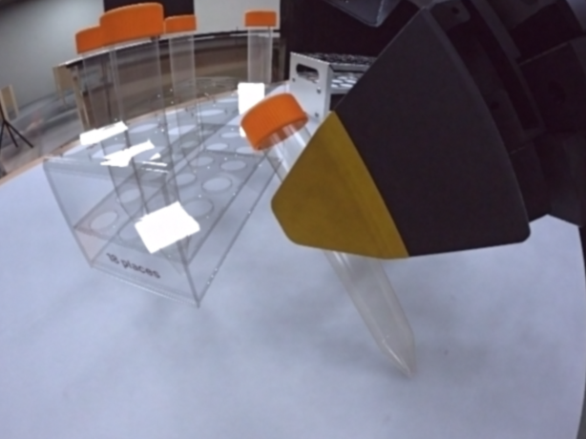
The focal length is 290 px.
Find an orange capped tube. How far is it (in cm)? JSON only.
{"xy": [385, 309], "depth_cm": 9.1}
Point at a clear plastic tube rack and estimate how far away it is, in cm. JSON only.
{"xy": [94, 208], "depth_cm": 10.3}
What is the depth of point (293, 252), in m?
0.16
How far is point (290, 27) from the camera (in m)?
1.20
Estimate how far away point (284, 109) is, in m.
0.08
